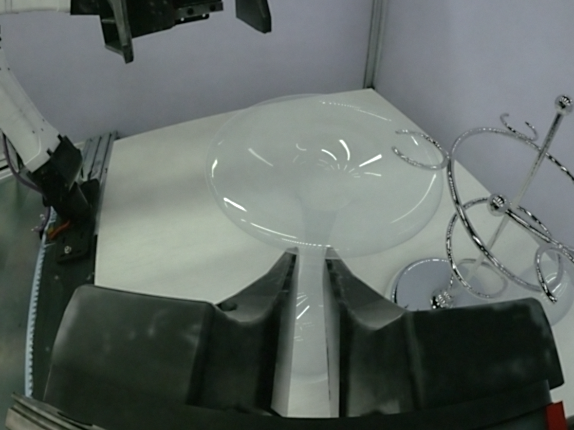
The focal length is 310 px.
Could you estimate how far the wine glass rack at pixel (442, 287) is from the fingertips of the gripper?
=> 30.6 centimeters
